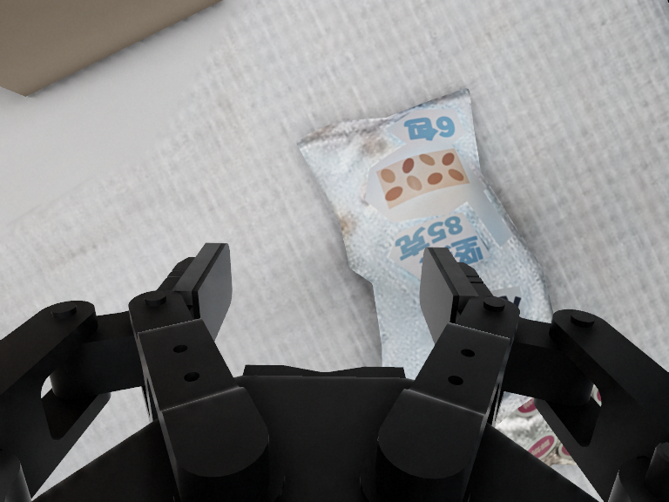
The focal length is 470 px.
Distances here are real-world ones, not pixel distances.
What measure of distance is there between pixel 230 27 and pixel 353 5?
78mm

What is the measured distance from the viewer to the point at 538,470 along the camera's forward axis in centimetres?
6.8

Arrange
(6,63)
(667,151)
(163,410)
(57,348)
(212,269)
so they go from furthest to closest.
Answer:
1. (667,151)
2. (6,63)
3. (212,269)
4. (57,348)
5. (163,410)

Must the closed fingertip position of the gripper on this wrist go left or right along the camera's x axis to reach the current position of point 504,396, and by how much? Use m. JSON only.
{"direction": "right", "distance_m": 0.103}

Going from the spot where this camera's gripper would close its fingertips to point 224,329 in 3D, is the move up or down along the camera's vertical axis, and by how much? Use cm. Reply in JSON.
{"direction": "down", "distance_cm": 4.3}

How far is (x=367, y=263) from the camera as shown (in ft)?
0.92

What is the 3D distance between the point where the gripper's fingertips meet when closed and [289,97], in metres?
0.18

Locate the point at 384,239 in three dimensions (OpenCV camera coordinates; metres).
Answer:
(0.029, -0.007, 0.274)

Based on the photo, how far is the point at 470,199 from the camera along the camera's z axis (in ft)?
0.88

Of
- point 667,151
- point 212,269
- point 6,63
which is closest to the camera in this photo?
point 212,269

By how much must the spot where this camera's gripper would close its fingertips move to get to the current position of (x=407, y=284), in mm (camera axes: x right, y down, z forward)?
(45, 12, 115)

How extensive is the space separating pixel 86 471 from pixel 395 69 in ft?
0.91

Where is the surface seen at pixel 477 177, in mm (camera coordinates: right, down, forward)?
(84, -43, 276)

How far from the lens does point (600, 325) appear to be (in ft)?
0.34

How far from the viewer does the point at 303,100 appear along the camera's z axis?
0.29 meters

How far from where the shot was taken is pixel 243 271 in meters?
0.30

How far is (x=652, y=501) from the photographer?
7.1 cm

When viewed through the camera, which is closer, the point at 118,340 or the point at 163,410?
the point at 163,410

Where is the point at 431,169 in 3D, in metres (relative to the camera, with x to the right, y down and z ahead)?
(0.056, -0.047, 0.267)

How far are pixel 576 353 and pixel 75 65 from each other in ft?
1.03

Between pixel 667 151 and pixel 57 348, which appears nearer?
pixel 57 348

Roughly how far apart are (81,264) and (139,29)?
0.15 m

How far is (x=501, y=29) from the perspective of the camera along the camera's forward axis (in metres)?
0.29

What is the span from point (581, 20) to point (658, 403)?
28.4 centimetres

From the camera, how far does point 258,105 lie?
29.6 centimetres

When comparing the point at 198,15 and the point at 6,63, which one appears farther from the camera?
the point at 198,15

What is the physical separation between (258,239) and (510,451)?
0.24m
